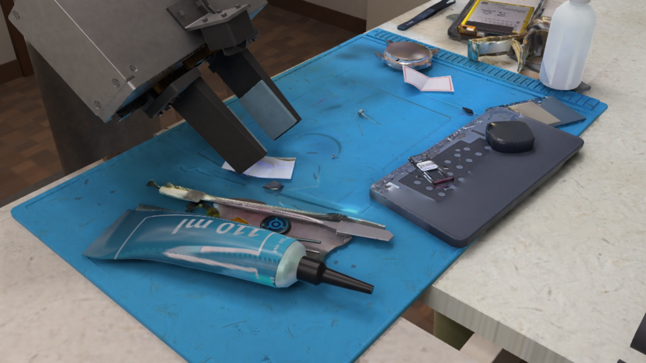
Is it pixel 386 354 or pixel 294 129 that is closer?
pixel 386 354

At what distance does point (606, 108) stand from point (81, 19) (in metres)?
0.409

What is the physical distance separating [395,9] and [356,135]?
1796 mm

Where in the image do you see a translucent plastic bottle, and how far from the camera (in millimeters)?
[562, 35], 521 millimeters

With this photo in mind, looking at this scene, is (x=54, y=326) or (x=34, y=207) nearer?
(x=54, y=326)

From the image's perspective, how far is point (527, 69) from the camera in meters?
0.587

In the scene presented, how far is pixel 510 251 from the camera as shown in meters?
0.392

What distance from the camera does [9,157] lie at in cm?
207.5

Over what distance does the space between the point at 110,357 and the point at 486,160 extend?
277 millimetres

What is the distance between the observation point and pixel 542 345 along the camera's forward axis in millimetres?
335

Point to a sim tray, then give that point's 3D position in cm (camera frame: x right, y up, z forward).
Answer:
(425, 166), at (7.1, 1.0, 44.4)

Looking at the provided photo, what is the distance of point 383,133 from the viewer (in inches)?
19.52

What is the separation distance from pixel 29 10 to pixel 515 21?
457 millimetres

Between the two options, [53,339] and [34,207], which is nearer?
[53,339]

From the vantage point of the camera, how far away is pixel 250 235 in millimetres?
362

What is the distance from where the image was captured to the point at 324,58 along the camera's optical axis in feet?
1.981

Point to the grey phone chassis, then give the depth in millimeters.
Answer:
(452,208), 410 millimeters

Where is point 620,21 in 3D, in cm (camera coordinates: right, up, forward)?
(31.7, 17.1, 68.8)

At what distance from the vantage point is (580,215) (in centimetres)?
42.1

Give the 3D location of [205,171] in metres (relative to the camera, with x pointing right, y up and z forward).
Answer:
(-0.083, 0.007, 0.455)
